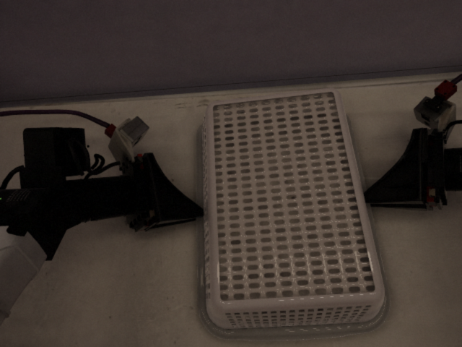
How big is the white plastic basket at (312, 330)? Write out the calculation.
Physical size ≈ 33.8 cm
Edges: (269, 94), (298, 340)
Apparent size = sqrt((298 - 269)^2 + (340 - 94)^2) = 248 px
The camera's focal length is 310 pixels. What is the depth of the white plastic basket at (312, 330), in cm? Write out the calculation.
Depth = focal length * physical size / apparent size = 310 * 33.8 / 248 = 42.2 cm
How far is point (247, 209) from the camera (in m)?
0.505
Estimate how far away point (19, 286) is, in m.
0.280
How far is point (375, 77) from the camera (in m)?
0.601
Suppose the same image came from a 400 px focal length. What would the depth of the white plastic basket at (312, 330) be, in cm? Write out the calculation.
Depth = focal length * physical size / apparent size = 400 * 33.8 / 248 = 54.5 cm
